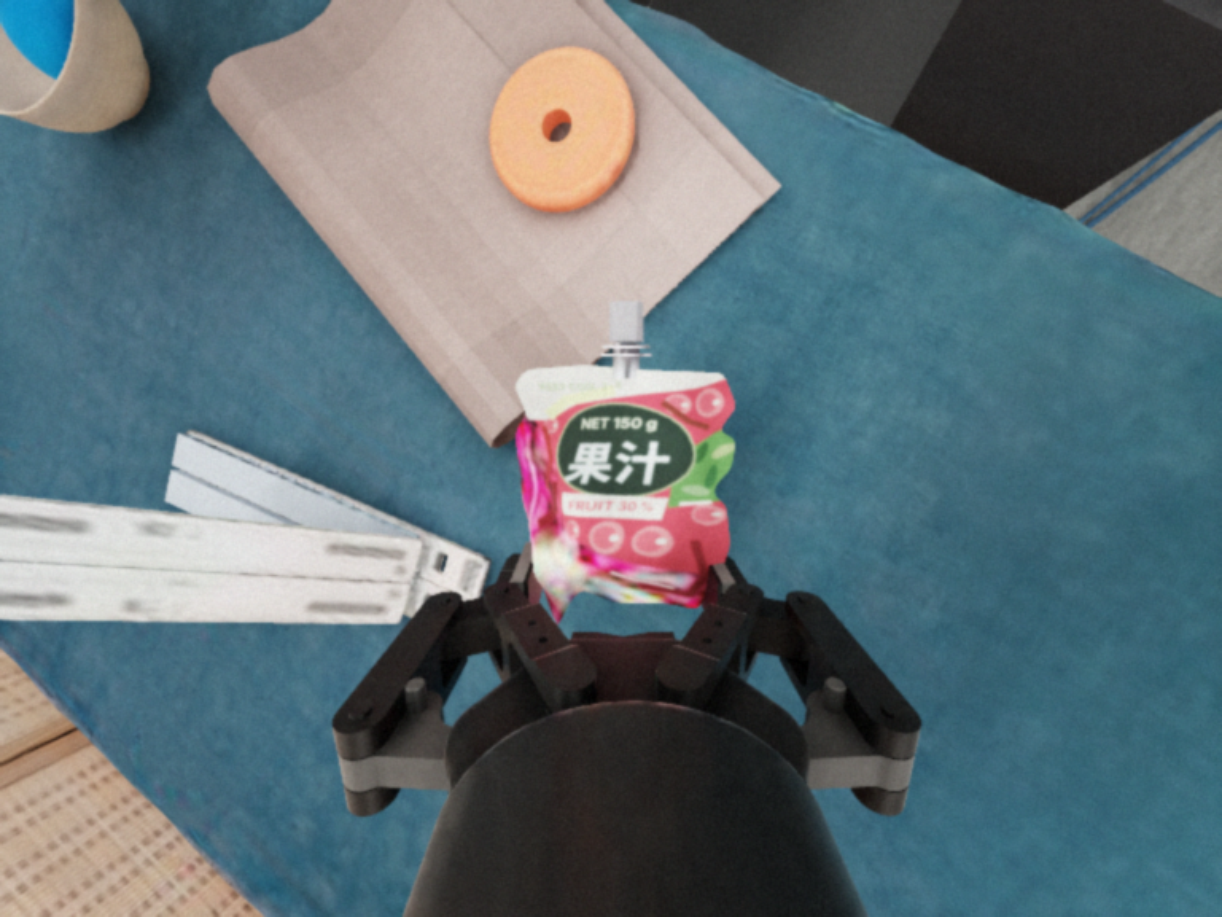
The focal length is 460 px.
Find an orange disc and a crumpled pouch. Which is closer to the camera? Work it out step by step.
Orange disc: pixel (576, 179), depth ≈ 26.0 cm
Crumpled pouch: pixel (611, 492), depth ≈ 17.0 cm
Compare the depths: 17.0 < 26.0
Closer to the camera: crumpled pouch
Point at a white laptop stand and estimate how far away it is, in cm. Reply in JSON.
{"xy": [309, 550], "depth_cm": 27.1}
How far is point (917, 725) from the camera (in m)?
0.105
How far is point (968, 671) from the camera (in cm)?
24.6
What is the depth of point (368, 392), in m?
0.320
